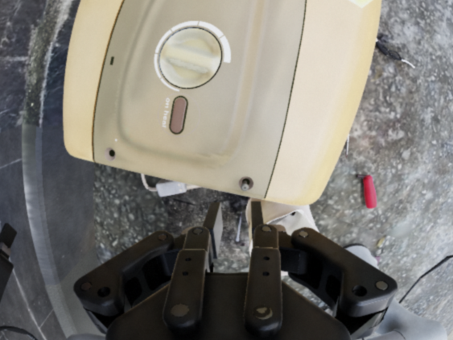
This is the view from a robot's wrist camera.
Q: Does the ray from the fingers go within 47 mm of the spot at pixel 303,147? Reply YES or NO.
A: NO
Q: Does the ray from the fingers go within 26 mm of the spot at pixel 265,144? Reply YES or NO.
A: NO
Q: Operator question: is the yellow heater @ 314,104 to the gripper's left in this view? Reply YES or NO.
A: NO
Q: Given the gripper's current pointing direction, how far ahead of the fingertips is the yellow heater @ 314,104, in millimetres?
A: around 59 mm
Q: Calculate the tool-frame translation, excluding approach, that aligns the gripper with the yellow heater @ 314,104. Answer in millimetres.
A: 66 mm right; 76 mm up
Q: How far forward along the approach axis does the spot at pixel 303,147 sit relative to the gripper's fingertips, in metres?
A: around 0.059 m
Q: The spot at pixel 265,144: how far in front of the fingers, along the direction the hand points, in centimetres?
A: around 5.6 cm
